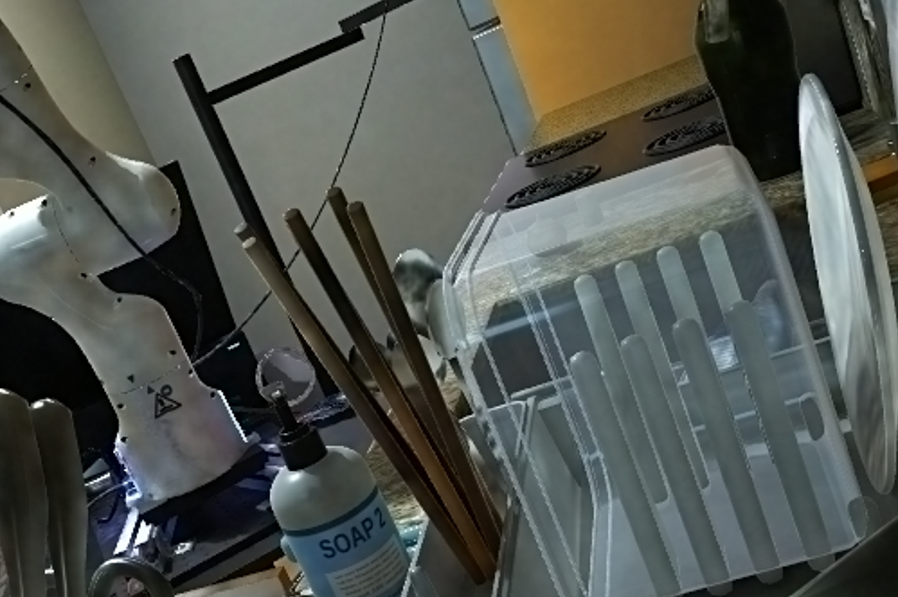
1. Estimate the clear container's real width, not how big it looks in the image. (in inches)
5.9 inches.
2. Along whichever side is longest, how long is the clear container (inches)?
8.6 inches.
3. The blue soap bottle seen at x=357, y=536 or the clear container: which one is farther away from the camera?
The blue soap bottle.
4. Depth reading at the white plate seen at x=839, y=229 (inches)?
23.6 inches.
